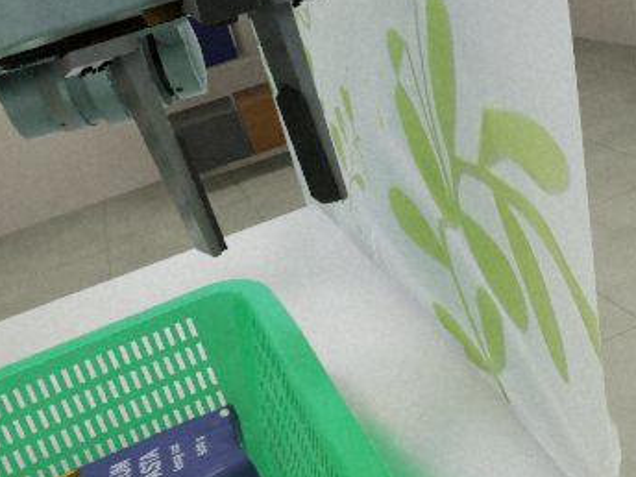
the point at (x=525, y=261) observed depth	15.4 in
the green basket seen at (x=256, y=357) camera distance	19.7 in
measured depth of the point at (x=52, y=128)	22.8 in
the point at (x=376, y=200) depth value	24.5 in
